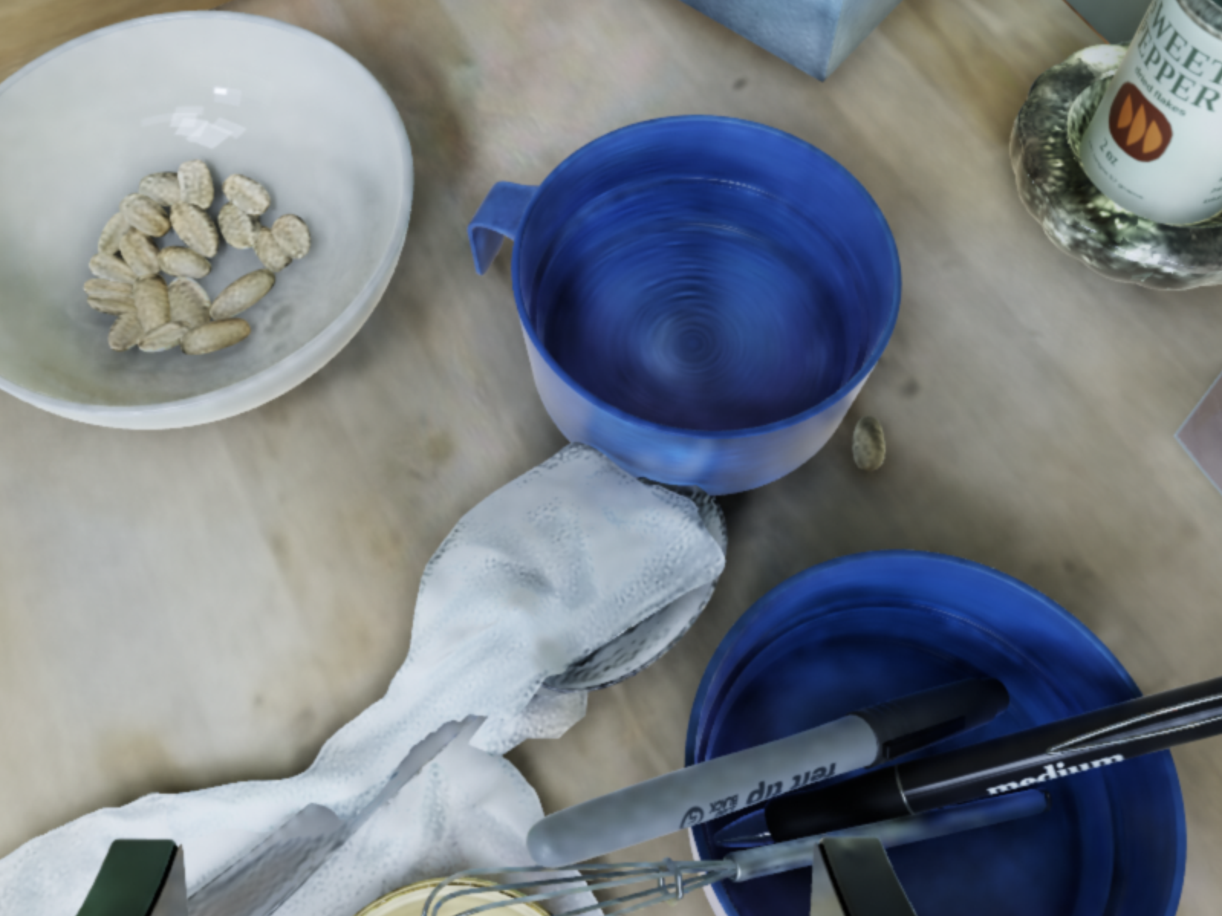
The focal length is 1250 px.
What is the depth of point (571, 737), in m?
0.33
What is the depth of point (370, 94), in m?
0.38
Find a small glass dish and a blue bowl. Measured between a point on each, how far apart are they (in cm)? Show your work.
Small glass dish: at (1082, 211), depth ≈ 37.3 cm
Blue bowl: at (656, 312), depth ≈ 38.8 cm
Gap in the image plane ≈ 12.9 cm
Depth gap = 38.8 - 37.3 = 1.5 cm
Distance = √(gap in the image plane² + depth gap²) = √(12.9² + 1.5²) = 13.0 cm
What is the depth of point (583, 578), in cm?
32.3
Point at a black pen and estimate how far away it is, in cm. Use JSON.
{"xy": [1030, 750], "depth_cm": 27.8}
